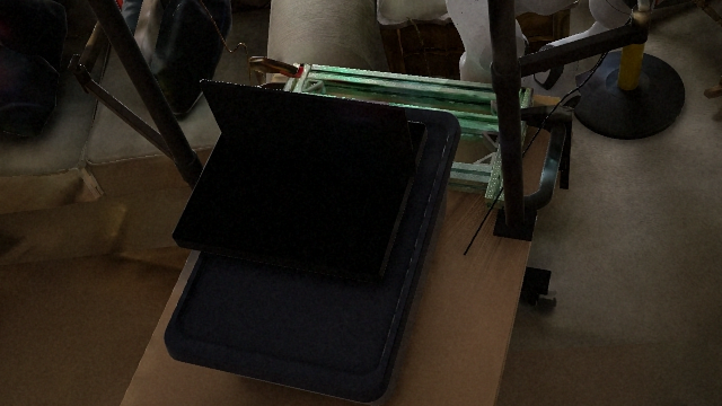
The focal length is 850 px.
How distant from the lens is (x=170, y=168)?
2251 millimetres

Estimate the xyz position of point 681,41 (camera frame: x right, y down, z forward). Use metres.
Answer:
(1.053, -0.531, 2.786)

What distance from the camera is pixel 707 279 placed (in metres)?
2.275

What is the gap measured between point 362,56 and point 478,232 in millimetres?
712

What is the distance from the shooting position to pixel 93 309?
2.519 metres

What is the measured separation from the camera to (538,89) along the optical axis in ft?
6.950

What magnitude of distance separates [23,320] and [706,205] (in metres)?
2.021

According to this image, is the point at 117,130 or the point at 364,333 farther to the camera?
the point at 117,130

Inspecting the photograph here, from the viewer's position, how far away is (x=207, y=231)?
134.9cm

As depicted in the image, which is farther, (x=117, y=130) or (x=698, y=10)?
(x=698, y=10)

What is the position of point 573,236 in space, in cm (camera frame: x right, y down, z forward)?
(60.5, 9.5, 241.6)

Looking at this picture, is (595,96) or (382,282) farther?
(595,96)

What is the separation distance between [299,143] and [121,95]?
1154 mm

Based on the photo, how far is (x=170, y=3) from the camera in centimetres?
222.5

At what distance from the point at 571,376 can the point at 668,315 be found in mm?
312

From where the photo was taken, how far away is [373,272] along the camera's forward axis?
4.130 feet

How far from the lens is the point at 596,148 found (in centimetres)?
258.5
